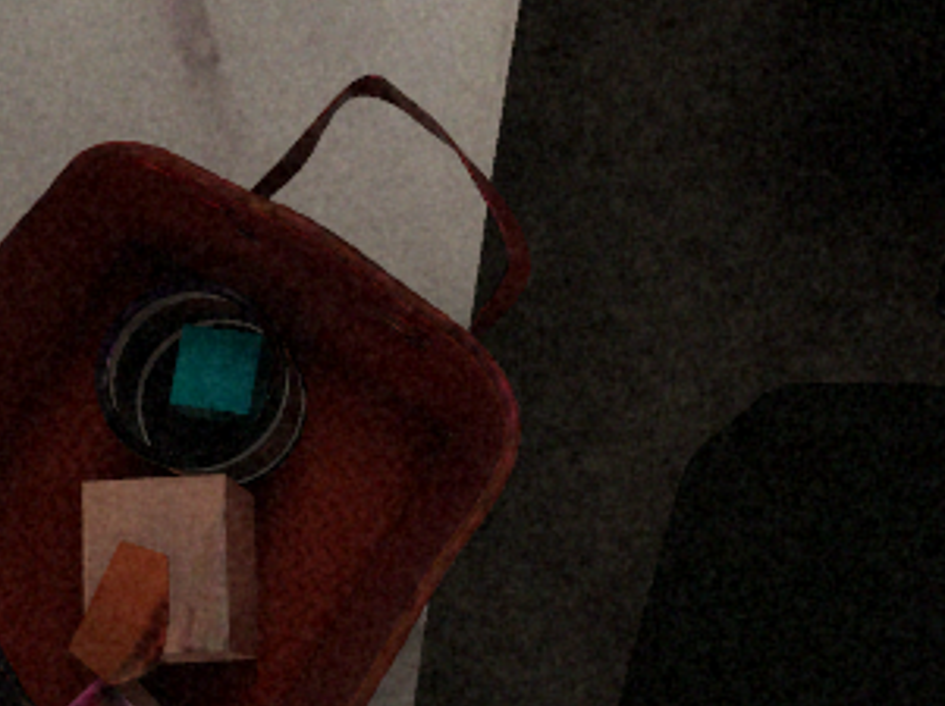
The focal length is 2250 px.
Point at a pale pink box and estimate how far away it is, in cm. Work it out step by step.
Location: (171, 594)
Edges: (157, 477), (165, 661)
Size in pixels = √((165 - 157)² + (661 - 477)²) = 184 px
Physical size ≈ 8.3 cm
Distance = focal length · physical size / size in pixels = 2250 · 8.3 / 184 = 101.5 cm
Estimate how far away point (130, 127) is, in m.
1.178
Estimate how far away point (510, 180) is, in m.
1.906
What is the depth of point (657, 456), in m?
1.849
